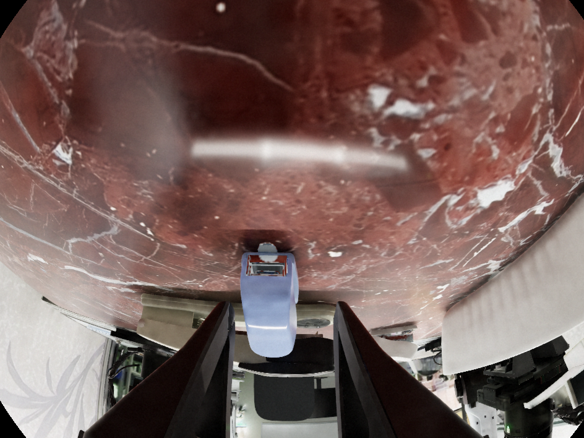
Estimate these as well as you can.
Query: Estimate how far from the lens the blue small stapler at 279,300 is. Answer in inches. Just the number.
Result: 4
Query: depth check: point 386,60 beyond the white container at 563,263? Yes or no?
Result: No
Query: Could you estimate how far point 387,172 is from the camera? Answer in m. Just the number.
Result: 0.07
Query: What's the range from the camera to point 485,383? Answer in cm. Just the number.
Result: 27
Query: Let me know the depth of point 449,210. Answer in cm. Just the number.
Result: 8
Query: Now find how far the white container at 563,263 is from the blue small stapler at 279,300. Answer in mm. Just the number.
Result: 163
